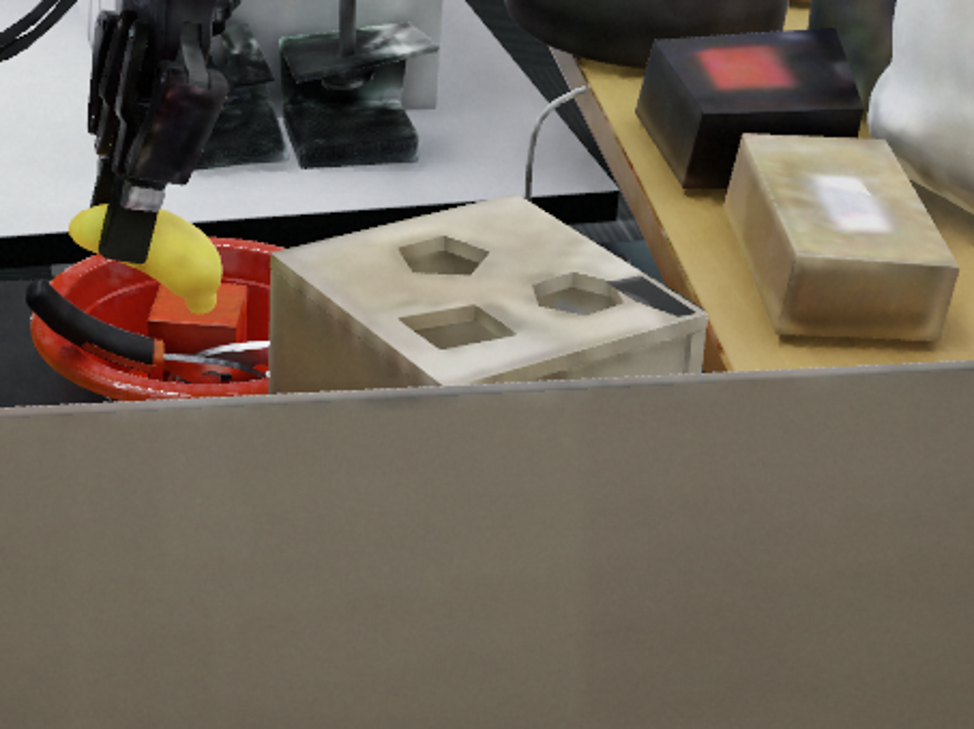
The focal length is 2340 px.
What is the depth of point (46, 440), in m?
0.425
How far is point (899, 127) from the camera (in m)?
1.371
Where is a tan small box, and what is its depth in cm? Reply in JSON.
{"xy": [809, 247], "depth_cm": 122.8}
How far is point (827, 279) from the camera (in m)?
1.221
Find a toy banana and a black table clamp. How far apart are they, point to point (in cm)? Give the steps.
Toy banana: pixel (181, 258), depth ≈ 105.5 cm
Black table clamp: pixel (348, 116), depth ≈ 173.4 cm
Difference across the image ≈ 12.2 cm
Depth difference = 173.4 - 105.5 = 67.9 cm
Total distance = sqrt(difference across the image^2 + depth difference^2) = sqrt(12.2^2 + 67.9^2) = 69.0 cm
